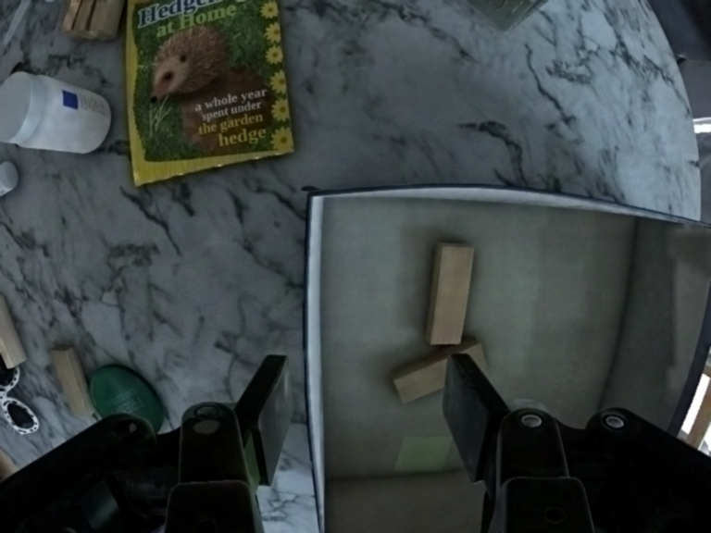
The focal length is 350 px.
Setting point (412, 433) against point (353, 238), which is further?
point (412, 433)

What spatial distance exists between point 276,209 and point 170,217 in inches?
3.35

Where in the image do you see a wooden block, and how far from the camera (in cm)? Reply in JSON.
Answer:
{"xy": [445, 285], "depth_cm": 25.1}

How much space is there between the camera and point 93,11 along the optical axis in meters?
0.181

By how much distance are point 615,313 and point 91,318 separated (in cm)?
50.1

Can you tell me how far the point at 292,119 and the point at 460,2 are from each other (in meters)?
0.172

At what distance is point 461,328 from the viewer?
0.260m

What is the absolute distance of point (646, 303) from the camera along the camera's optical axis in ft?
0.839

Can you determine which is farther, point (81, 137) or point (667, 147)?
point (667, 147)

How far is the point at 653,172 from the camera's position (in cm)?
26.2

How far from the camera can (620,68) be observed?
0.240 meters

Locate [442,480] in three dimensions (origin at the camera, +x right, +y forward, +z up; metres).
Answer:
(0.085, 0.297, -0.210)

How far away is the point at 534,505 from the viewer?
35 mm

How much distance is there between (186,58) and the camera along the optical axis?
0.214 meters

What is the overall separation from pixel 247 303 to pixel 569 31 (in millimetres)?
370

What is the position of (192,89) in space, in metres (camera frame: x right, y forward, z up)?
(-0.121, 0.220, 0.131)

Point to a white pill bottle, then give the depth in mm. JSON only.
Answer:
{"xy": [68, 120], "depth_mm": 173}

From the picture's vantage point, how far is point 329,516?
0.835 ft

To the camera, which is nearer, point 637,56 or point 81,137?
point 81,137
